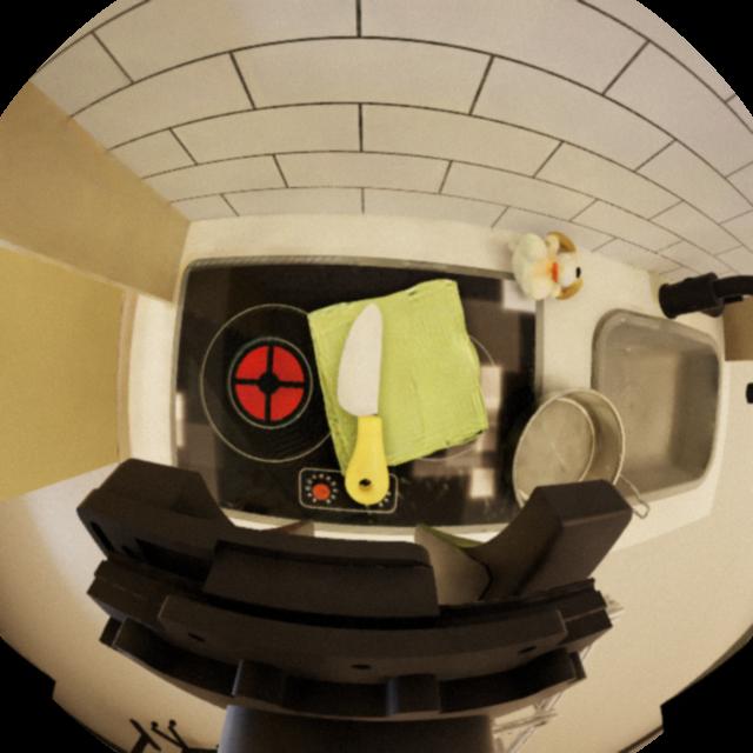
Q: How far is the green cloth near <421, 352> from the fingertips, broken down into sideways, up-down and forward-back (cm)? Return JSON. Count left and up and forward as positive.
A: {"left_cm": -3.5, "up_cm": 6.6, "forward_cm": 8.4}
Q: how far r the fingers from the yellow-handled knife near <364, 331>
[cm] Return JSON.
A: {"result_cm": 11.6}
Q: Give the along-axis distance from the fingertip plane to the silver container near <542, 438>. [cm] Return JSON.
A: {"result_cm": 6.7}
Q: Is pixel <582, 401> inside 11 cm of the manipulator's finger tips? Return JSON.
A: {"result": false}
